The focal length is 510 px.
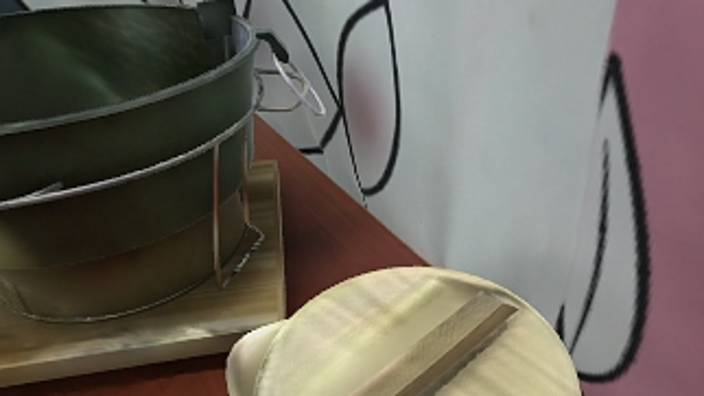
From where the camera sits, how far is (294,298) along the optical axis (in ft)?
1.163

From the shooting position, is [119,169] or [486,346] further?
[119,169]

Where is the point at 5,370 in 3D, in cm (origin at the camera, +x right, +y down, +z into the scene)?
(-18.5, 9.5, 28.4)

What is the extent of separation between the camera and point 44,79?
1.321 feet

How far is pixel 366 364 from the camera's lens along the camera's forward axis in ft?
0.496

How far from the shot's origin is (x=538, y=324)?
6.17 inches

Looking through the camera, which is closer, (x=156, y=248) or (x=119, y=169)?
(x=119, y=169)

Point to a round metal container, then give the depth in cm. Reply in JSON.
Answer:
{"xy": [75, 169], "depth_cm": 23.8}

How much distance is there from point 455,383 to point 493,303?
27 millimetres

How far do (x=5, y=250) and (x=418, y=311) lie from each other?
0.209m

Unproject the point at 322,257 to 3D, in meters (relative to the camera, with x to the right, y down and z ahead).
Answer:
(-0.020, 0.048, 0.393)

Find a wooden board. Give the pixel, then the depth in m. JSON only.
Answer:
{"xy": [47, 357], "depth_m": 0.286}

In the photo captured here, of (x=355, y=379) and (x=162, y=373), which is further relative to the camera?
(x=162, y=373)

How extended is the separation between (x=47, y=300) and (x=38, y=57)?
0.623 feet

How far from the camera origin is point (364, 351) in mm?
155

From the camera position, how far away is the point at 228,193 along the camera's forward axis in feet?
1.023

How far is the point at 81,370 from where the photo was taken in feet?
0.956

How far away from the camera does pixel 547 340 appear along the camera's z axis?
0.151 metres

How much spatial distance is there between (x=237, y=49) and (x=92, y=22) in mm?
122
